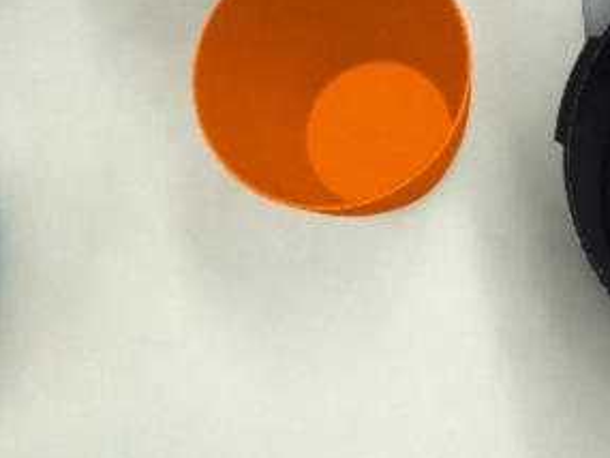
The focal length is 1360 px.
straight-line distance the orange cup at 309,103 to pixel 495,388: 0.109 metres
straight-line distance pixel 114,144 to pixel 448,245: 0.120 metres
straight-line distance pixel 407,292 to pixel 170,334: 0.080 metres
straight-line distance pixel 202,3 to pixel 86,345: 0.123 metres
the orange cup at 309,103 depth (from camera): 0.445 metres
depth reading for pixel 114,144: 0.465 metres
